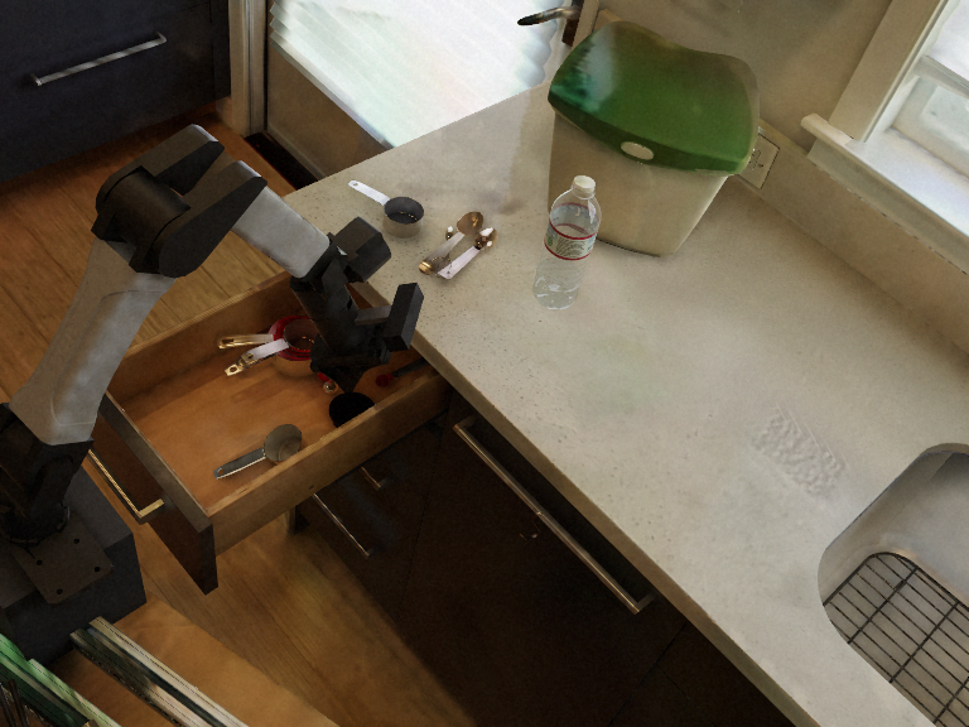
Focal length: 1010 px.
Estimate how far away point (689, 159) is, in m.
1.285
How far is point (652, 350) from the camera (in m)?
1.349
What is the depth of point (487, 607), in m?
1.565
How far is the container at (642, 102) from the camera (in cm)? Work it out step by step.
True size ≈ 28.5 cm
Opposite edges: (609, 243), (677, 44)
Size in pixels = √((677 − 609)² + (243 − 44)²) = 210 px
Depth = focal length × true size / size in pixels = 1010 × 28.5 / 210 = 137.1 cm
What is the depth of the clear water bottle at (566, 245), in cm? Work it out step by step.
True size ≈ 6.1 cm
Opposite edges: (544, 239), (590, 252)
Size in pixels = √((590 − 544)² + (252 − 239)²) = 48 px
Depth = focal length × true size / size in pixels = 1010 × 6.1 / 48 = 128.4 cm
